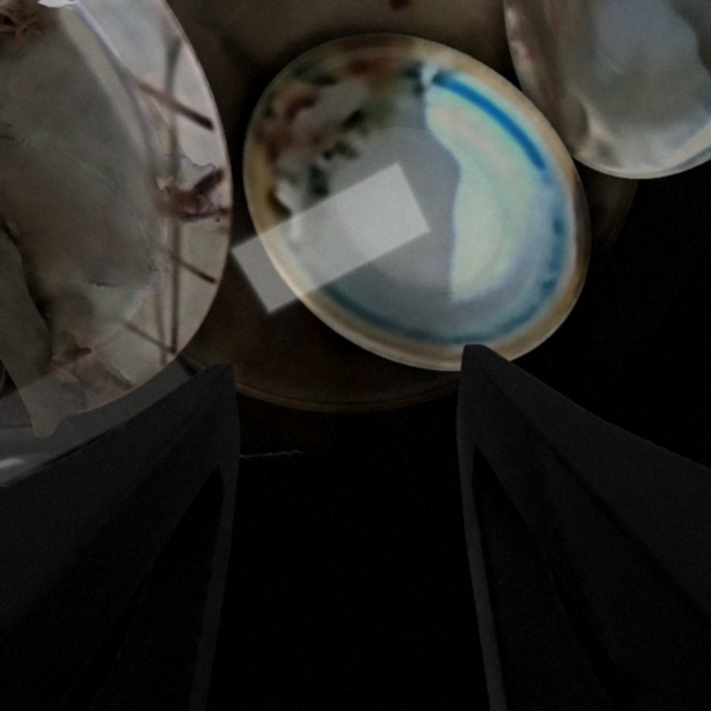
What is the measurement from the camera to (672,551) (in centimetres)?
4.3

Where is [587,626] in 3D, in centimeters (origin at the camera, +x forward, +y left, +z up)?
(25.1, -7.8, -9.2)

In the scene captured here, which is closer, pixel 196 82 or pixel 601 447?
pixel 601 447

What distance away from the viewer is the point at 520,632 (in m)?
0.082

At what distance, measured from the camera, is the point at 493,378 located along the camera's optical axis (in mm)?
81

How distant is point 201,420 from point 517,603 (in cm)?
4.1

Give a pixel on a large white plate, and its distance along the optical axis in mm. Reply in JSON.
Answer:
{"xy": [180, 93], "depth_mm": 224}

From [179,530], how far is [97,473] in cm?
3.1

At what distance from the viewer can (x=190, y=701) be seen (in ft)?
0.267

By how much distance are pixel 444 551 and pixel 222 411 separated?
230 mm

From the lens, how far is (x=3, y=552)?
49 mm

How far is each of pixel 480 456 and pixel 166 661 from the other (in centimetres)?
4.3

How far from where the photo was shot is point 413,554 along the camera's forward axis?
1.023 feet

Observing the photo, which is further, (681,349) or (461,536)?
(461,536)

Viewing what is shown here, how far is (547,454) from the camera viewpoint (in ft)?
0.200

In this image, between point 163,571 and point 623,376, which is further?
point 623,376

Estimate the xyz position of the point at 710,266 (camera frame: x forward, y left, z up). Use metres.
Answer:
(0.268, -0.128, 0.032)

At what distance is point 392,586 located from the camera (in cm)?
30.4
